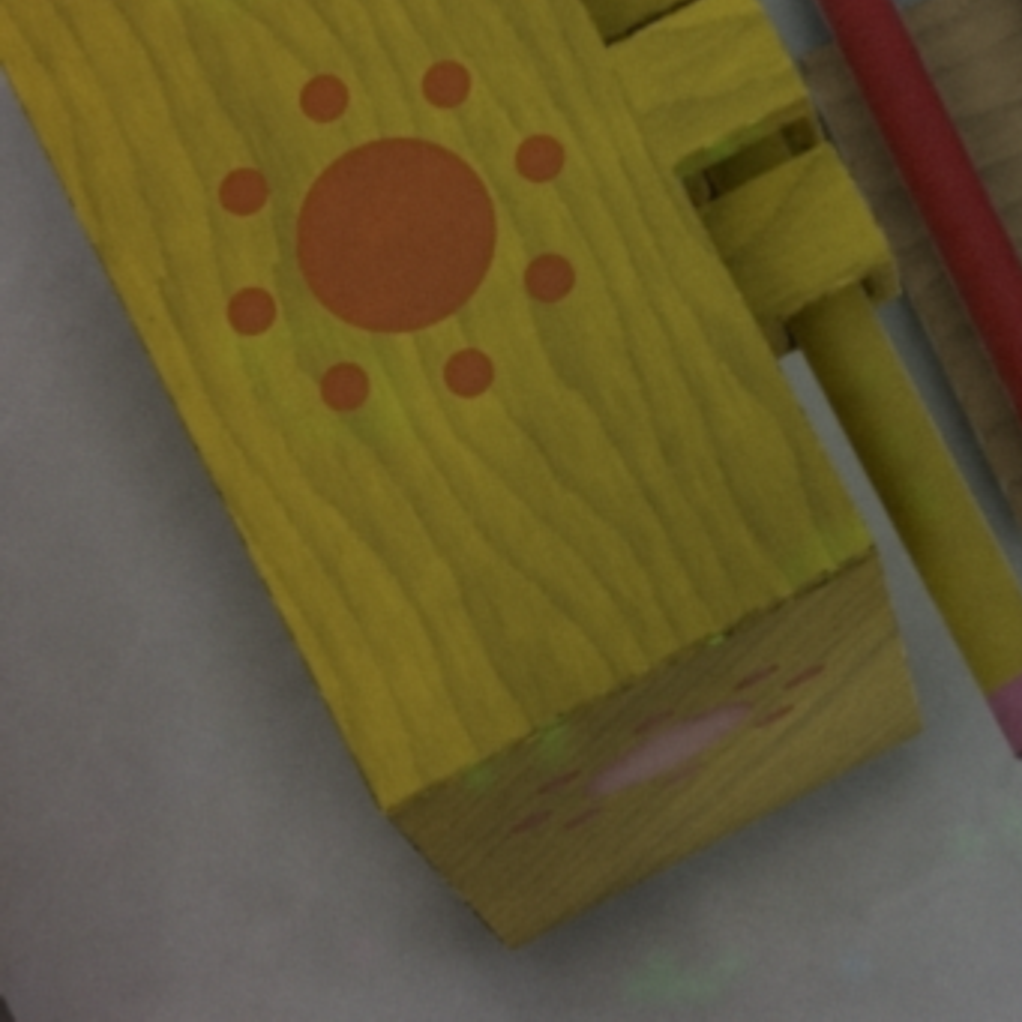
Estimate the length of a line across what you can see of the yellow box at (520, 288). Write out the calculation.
Actual size: about 7.2 cm
Endpoints: (199, 455), (821, 133)
Size in pixels = sqrt((821 - 199)^2 + (455 - 133)^2) = 700 px
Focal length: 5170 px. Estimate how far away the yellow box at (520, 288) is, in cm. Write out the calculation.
Depth = focal length * actual size / size in pixels = 5170 * 7.2 / 700 = 53.2 cm
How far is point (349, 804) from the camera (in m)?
0.598
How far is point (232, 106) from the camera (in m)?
0.514
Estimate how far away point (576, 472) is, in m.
0.502
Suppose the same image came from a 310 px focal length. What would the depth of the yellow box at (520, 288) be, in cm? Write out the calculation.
Depth = focal length * actual size / size in pixels = 310 * 7.2 / 700 = 3.2 cm
